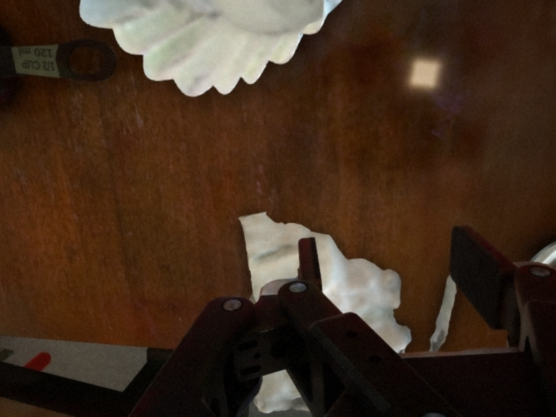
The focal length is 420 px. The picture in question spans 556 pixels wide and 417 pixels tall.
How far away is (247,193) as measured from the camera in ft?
0.879

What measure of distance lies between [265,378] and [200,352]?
0.649 ft

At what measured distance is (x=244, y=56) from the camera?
0.732 feet

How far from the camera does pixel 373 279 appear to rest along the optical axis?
260 mm

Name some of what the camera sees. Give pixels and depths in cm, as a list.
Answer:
- black measuring cup (36, 56): 22.6 cm

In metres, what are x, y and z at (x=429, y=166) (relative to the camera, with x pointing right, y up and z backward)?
(0.085, 0.024, -0.237)

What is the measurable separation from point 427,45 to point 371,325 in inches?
6.54

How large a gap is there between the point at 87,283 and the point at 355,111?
234mm

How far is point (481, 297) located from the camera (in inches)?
5.48

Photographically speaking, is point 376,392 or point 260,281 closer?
point 376,392

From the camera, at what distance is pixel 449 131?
22.9 centimetres

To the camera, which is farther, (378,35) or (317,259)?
(378,35)

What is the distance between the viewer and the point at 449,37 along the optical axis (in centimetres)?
21.5

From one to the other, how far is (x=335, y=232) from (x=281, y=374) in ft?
0.325

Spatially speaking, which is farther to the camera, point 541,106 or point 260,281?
point 260,281

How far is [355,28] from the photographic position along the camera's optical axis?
0.224 metres

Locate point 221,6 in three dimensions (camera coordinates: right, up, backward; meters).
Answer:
(-0.031, 0.112, -0.235)

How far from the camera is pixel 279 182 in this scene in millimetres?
261
